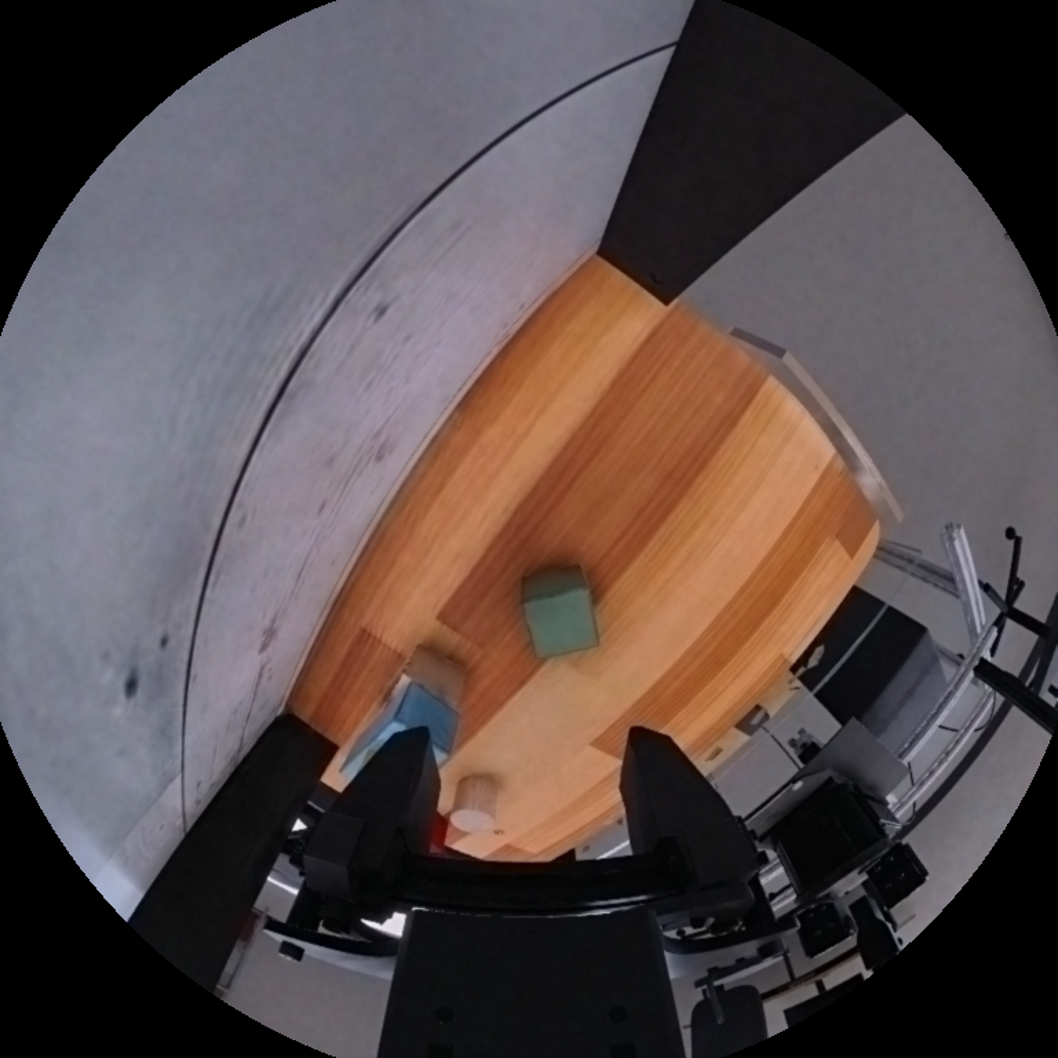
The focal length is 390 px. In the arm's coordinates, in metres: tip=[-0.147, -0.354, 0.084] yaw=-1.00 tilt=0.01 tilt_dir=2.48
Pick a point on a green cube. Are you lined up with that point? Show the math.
Green cube: at (566, 630)
Spot straight below the gripper: (531, 642)
Offset right in the picture ≈ 0.015 m
Offset up in the picture ≈ 0.006 m
Picture right, in the arm's axes = (cos(yaw), sin(yaw)) = (cos(-1.00), sin(-1.00)) = (0.540, -0.841)
Picture up, in the arm's axes = (-sin(yaw), cos(yaw)) = (0.841, 0.540)
Move = offset right · picture right + offset up · picture up = 0.015 · (0.540, -0.841) + 0.006 · (0.841, 0.540) = (0.013, -0.009) m
Target = tip + move = (-0.147, -0.354) + (0.013, -0.009) = (-0.134, -0.363) m
Distance to move = √(0.013² + (-0.009)²) = 0.016 m
Lined up (within 0.02 m)? 0.016 < 0.02, so yes
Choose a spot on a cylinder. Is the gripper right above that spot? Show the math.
Cylinder: at (470, 790)
Spot straight below the gripper: (531, 642)
Offset right in the picture ≈ -0.038 m
Offset up in the picture ≈ -0.124 m
Picture right, in the arm's axes = (cos(yaw), sin(yaw)) = (cos(-1.00), sin(-1.00)) = (0.540, -0.841)
Picture up, in the arm's axes = (-sin(yaw), cos(yaw)) = (0.841, 0.540)
Move = offset right · picture right + offset up · picture up = -0.038 · (0.540, -0.841) + (-0.124) · (0.841, 0.540) = (-0.125, -0.035) m
Target = tip + move = (-0.147, -0.354) + (-0.125, -0.035) = (-0.272, -0.389) m
Distance to move = √((-0.125)² + (-0.035)²) = 0.130 m
Lined up (within 0.02 m)? 0.130 ≥ 0.02, so no
